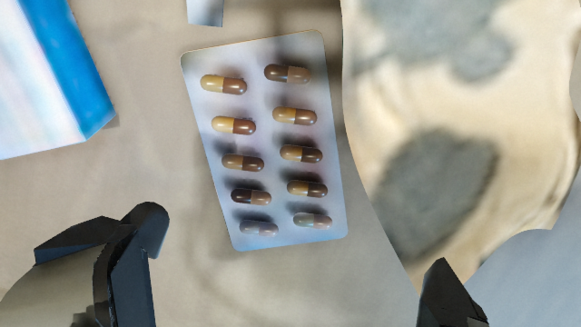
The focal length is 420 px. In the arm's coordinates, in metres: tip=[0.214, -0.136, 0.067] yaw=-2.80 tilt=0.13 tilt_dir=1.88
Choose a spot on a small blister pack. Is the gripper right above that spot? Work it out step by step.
Small blister pack: pixel (259, 154)
Going straight down, the gripper lands at: (293, 186)
Error right in the picture ~ -0.015 m
Error up in the picture ~ 0.012 m
Picture right, in the arm's axes = (cos(yaw), sin(yaw)) = (cos(-2.80), sin(-2.80)) = (-0.942, -0.335)
Picture up, in the arm's axes = (-sin(yaw), cos(yaw)) = (0.335, -0.942)
Move = error right * picture right + error up * picture up = -0.015 * (-0.942, -0.335) + 0.012 * (0.335, -0.942) = (0.018, -0.006) m
Goal = tip + move = (0.214, -0.136) + (0.018, -0.006) = (0.232, -0.142) m
Distance to move = sqrt(0.018**2 + (-0.006)**2) = 0.019 m
Lined up (within 0.02 m)? 0.019 < 0.02, so yes
